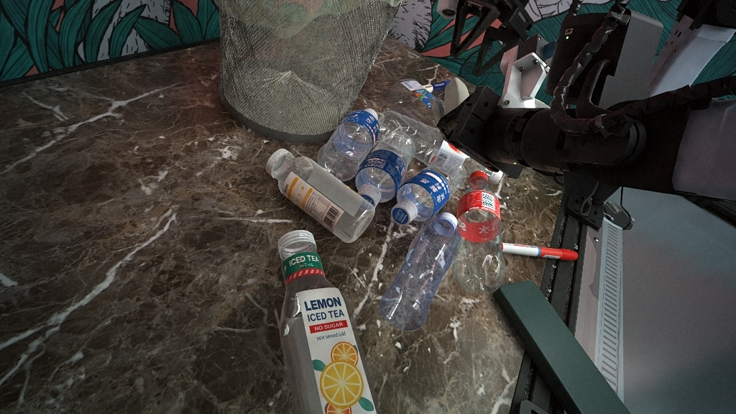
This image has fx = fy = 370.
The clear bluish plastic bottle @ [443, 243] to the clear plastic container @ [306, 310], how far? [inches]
7.8 inches

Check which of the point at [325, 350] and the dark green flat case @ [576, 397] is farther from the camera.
the dark green flat case @ [576, 397]

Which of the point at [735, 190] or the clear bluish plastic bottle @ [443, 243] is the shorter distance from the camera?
the point at [735, 190]

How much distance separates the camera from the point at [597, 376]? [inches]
16.7 inches

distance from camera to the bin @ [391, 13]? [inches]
18.9 inches

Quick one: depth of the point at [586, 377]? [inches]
16.5 inches

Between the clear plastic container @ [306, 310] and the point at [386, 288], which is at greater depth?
the point at [386, 288]

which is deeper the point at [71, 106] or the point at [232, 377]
the point at [71, 106]

